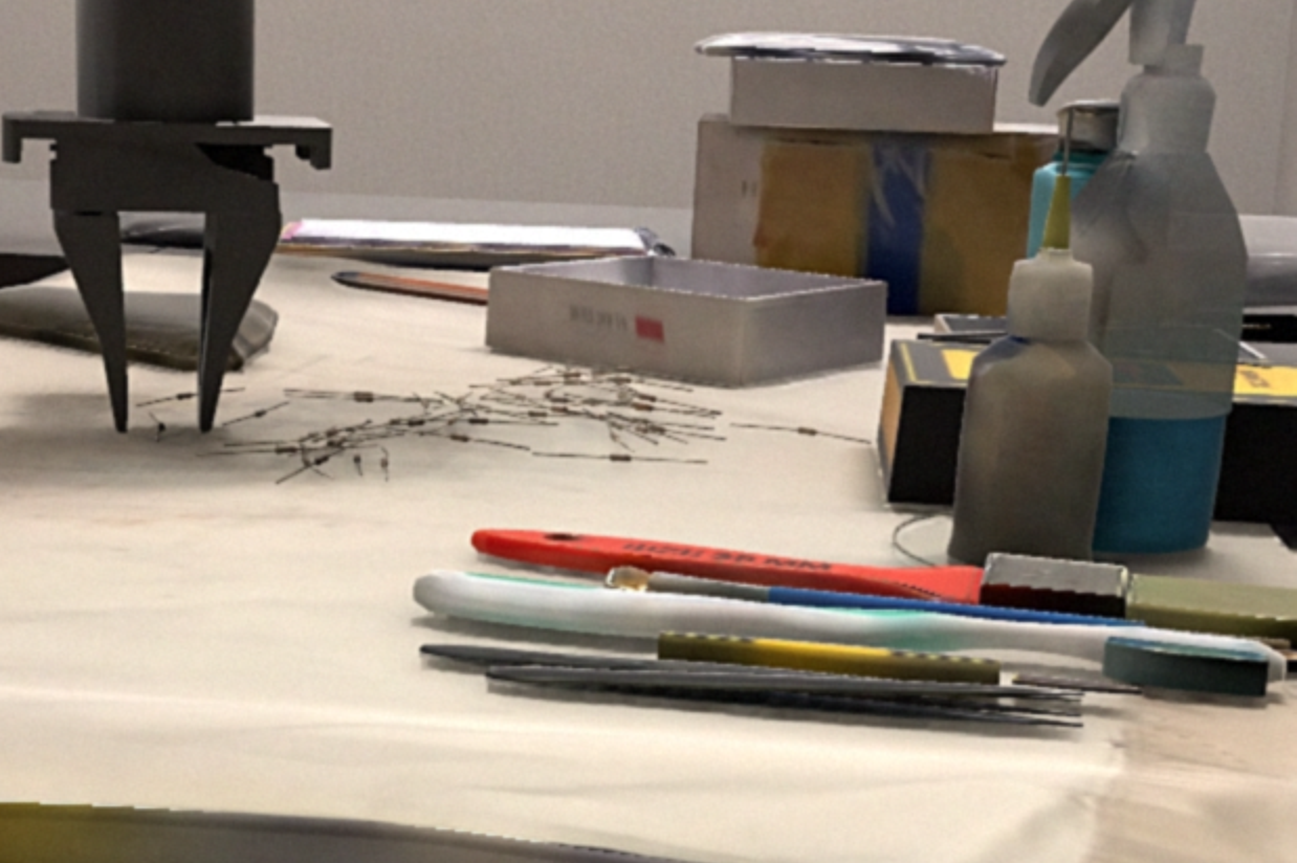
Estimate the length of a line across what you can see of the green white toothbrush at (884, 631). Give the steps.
Real size ≈ 19.3 cm
Opposite edges: (414, 586), (1286, 670)
Size in the image = √((1286 − 414)² + (670 − 586)²) = 876 px
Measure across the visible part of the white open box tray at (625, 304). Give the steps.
Real size ≈ 16.6 cm
Opposite edges: (488, 295), (884, 341)
Size in the image = √((884 − 488)² + (341 − 295)²) = 399 px
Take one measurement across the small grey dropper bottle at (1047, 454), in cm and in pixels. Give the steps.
Real size ≈ 3.7 cm
Opposite edges: (960, 445), (1103, 461)
Size in the image = √((1103 − 960)² + (461 − 445)²) = 144 px
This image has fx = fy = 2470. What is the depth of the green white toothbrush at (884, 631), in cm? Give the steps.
Depth = focal length × real size / size in the image = 2470 × 19.3 / 876 = 54.4 cm
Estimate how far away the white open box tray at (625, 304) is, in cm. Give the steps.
Depth = focal length × real size / size in the image = 2470 × 16.6 / 399 = 102.8 cm
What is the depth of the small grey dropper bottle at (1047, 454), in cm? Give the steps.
Depth = focal length × real size / size in the image = 2470 × 3.7 / 144 = 63.5 cm
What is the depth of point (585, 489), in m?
0.740
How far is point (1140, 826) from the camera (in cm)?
41.9
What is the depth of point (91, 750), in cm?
44.1
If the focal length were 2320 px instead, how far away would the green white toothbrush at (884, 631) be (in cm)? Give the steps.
Depth = focal length × real size / size in the image = 2320 × 19.3 / 876 = 51.1 cm
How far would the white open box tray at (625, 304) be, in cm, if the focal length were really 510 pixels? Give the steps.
Depth = focal length × real size / size in the image = 510 × 16.6 / 399 = 21.2 cm
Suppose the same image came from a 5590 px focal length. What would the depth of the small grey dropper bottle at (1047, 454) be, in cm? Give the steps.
Depth = focal length × real size / size in the image = 5590 × 3.7 / 144 = 143.6 cm
